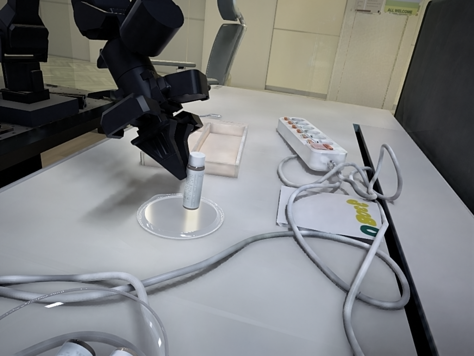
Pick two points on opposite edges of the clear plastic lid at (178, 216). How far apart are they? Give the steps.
Physical size: about 12.2 cm
Opposite edges: (137, 216), (223, 216)
Size in the image = 223 - 137 = 86 px
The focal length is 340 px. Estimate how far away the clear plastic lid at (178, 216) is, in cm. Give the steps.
Distance = focal length * physical size / size in the image = 340 * 12.2 / 86 = 48.2 cm
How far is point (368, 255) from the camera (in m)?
0.392
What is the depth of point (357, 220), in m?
0.500
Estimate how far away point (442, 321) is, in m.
0.356
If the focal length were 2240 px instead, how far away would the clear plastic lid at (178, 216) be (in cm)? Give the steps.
Distance = focal length * physical size / size in the image = 2240 * 12.2 / 86 = 317.8 cm
